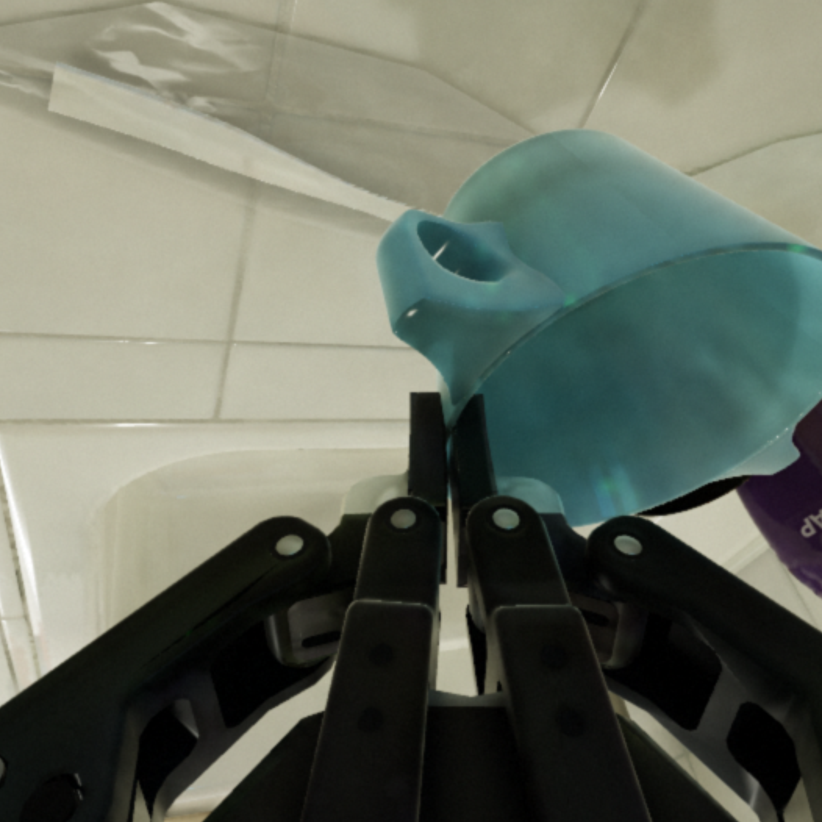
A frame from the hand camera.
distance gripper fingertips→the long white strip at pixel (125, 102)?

5.4 in

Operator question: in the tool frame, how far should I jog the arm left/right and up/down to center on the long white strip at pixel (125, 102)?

left 3.6 in, then up 2.2 in

